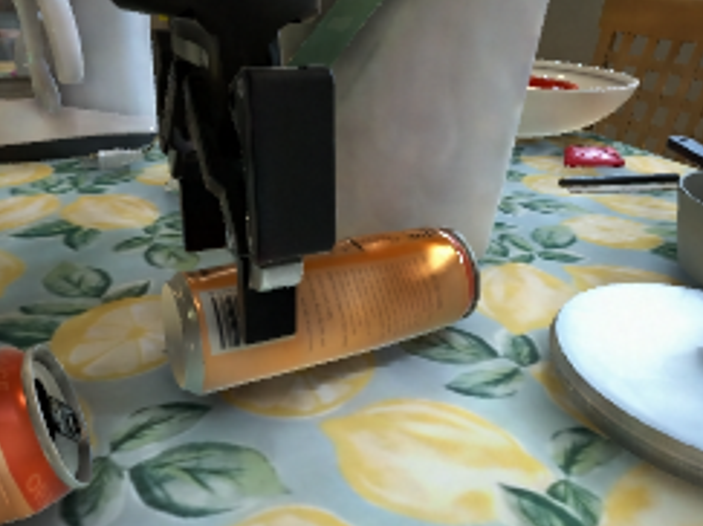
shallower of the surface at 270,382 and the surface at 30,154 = The surface at 270,382.
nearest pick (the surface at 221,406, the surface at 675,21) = The surface at 221,406.
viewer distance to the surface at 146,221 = 45.1 cm.
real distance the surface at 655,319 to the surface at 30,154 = 55.8 cm.
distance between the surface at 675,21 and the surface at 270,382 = 127.8 cm.
